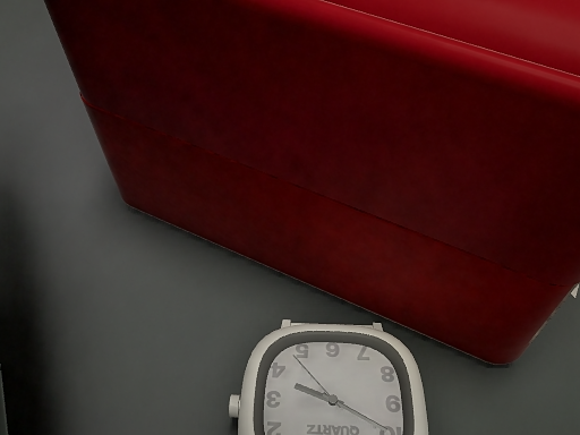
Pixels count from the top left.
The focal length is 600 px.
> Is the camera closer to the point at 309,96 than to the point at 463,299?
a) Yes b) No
a)
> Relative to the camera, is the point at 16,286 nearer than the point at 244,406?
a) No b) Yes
a)
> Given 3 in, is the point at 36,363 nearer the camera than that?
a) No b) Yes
a)
